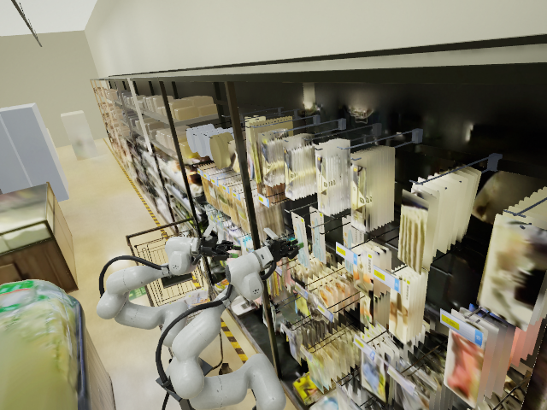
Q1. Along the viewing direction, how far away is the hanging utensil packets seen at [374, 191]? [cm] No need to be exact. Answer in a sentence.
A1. In this image, the depth of the hanging utensil packets seen at [374, 191] is roughly 105 centimetres.

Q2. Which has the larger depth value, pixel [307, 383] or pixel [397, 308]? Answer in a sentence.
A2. Between pixel [307, 383] and pixel [397, 308], the greater distance from the camera belongs to pixel [307, 383].

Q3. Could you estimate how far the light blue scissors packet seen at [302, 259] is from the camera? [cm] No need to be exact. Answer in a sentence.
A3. The z-distance from the camera to the light blue scissors packet seen at [302, 259] is 150 centimetres.

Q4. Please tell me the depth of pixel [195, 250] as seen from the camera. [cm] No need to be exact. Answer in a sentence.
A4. The camera depth at pixel [195, 250] is 147 centimetres.

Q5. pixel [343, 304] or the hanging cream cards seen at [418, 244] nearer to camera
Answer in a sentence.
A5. Between pixel [343, 304] and the hanging cream cards seen at [418, 244], the one that comes first in depth is the hanging cream cards seen at [418, 244].

